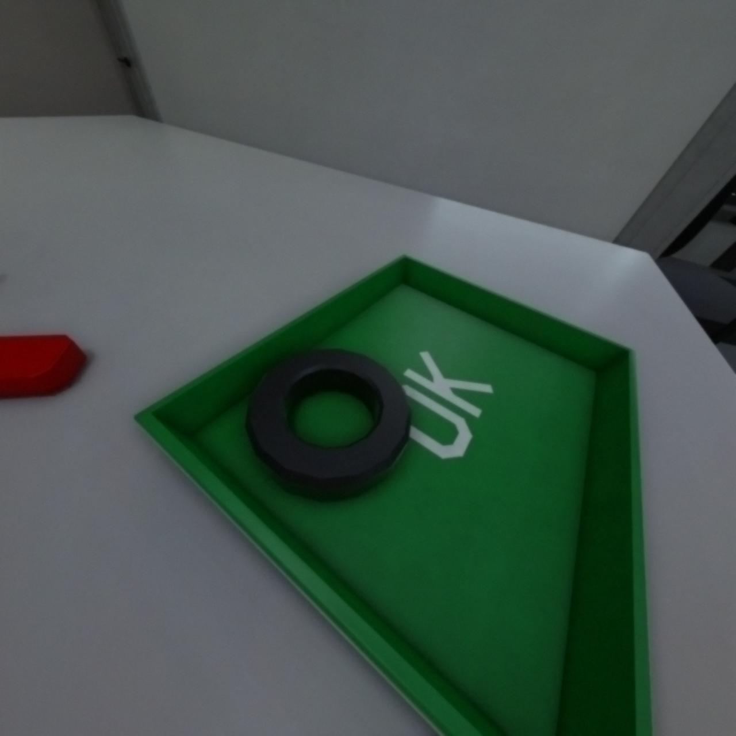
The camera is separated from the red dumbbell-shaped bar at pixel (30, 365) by 7.6 centimetres.
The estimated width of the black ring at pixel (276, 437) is 4.0 centimetres.
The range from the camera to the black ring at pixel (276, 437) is 6.2 centimetres.
